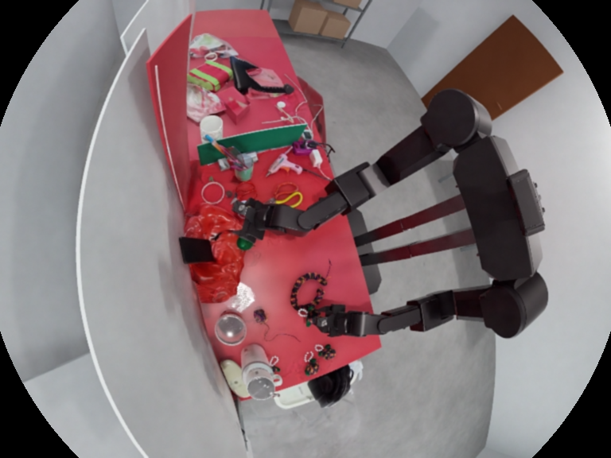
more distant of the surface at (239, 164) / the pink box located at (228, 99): The pink box located at (228, 99).
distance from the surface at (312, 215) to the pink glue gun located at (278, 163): 35.8 centimeters.
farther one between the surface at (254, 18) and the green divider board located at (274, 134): The surface at (254, 18).
